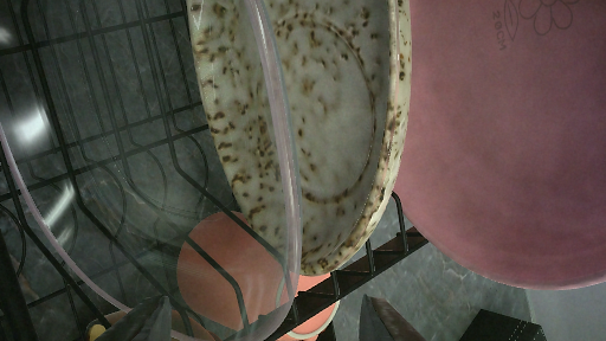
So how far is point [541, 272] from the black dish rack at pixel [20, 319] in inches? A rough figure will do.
7
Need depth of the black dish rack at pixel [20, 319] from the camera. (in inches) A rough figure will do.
7
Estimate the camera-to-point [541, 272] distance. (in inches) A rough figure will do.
9
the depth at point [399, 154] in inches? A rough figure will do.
8
